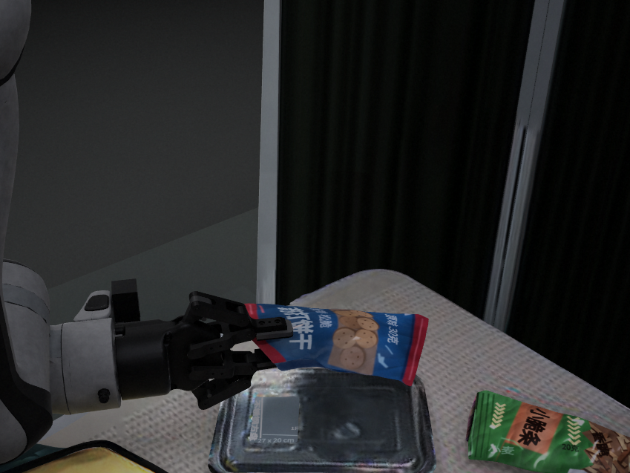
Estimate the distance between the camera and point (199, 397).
About 0.854 m
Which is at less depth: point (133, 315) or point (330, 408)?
Point (133, 315)
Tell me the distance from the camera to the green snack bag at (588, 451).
About 0.913 m
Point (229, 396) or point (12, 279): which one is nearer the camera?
Point (12, 279)
